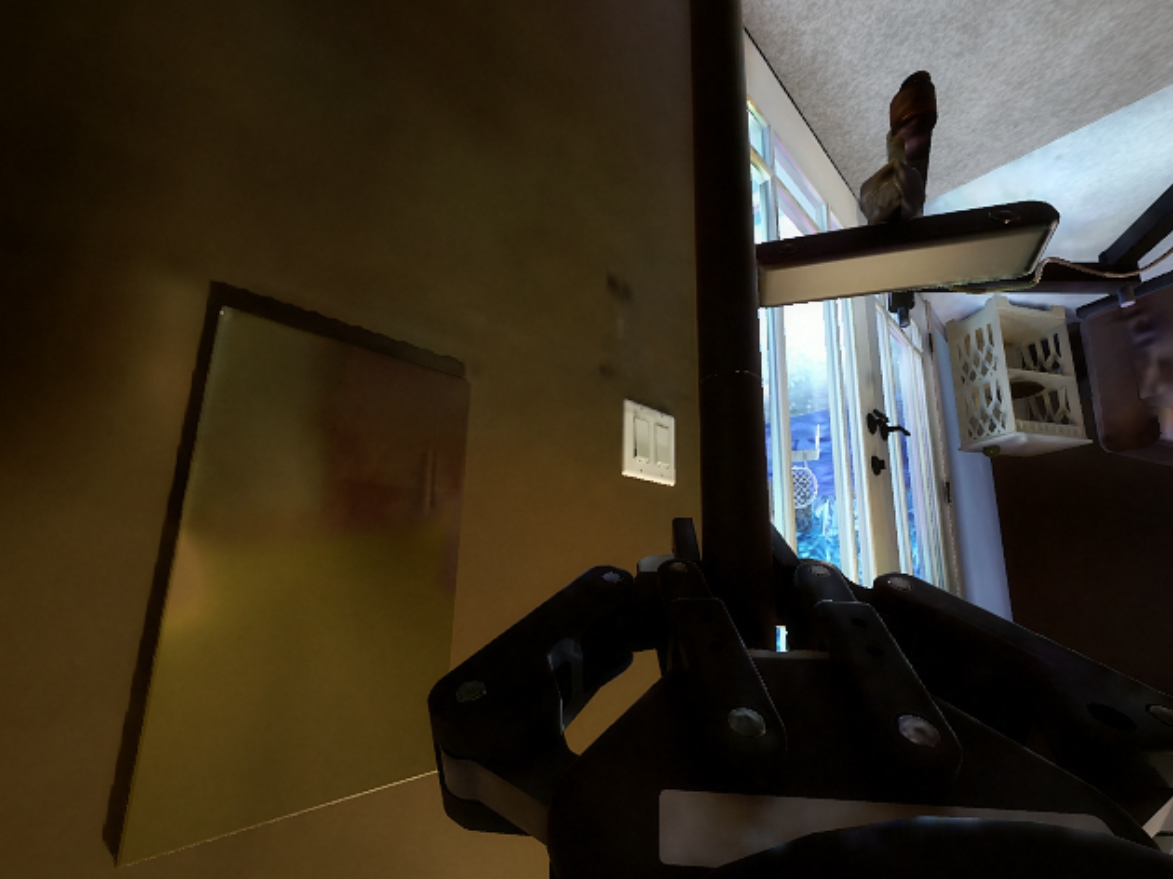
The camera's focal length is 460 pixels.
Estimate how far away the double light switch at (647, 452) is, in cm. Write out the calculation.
Actual size: about 11.5 cm
Edges: (647, 406), (647, 480)
Apparent size = 480 - 406 = 74 px
Distance = focal length * actual size / apparent size = 460 * 11.5 / 74 = 71.5 cm
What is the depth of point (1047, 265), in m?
0.493
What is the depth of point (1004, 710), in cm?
10.1
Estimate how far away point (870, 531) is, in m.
1.357
